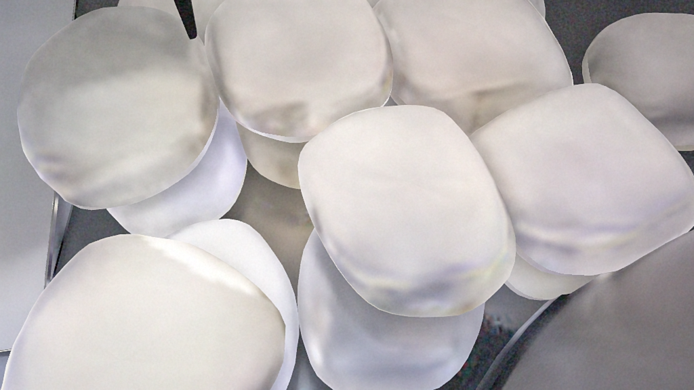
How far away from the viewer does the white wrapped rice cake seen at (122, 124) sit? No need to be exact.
approximately 19 centimeters

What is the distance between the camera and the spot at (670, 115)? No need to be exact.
approximately 26 centimeters

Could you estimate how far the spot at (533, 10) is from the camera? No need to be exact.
approximately 25 centimeters

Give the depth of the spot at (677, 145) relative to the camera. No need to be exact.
approximately 27 centimeters

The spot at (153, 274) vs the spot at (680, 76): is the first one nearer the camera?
yep

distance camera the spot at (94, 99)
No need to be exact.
approximately 19 centimeters

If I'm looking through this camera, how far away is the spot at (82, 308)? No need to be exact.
approximately 16 centimeters

